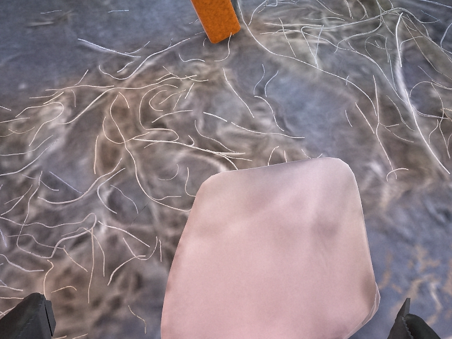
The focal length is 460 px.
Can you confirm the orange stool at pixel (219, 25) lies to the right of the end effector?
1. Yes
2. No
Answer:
2. No
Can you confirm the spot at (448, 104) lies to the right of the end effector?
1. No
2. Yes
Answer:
2. Yes
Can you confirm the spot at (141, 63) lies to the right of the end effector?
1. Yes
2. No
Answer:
2. No
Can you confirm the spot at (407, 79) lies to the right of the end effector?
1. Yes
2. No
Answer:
1. Yes
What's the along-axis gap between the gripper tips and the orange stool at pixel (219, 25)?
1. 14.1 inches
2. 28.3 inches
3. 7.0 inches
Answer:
1. 14.1 inches
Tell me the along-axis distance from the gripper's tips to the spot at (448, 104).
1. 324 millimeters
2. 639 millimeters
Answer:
1. 324 millimeters
